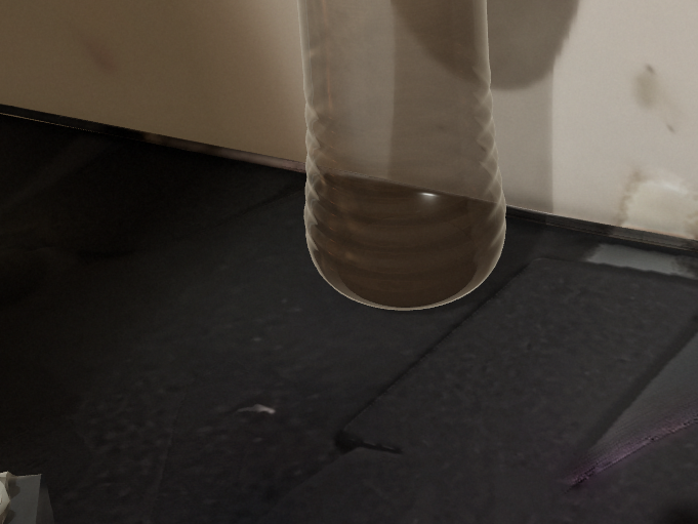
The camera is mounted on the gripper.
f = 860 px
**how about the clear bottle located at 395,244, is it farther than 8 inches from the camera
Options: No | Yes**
Yes

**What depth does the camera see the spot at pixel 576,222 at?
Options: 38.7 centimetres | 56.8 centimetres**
38.7 centimetres

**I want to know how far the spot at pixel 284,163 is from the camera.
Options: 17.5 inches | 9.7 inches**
17.5 inches

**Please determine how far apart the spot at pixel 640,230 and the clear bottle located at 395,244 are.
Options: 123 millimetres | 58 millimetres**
123 millimetres

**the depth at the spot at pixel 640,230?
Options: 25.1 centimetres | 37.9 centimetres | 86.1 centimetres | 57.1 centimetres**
37.9 centimetres

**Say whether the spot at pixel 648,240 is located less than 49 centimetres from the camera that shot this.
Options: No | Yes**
Yes

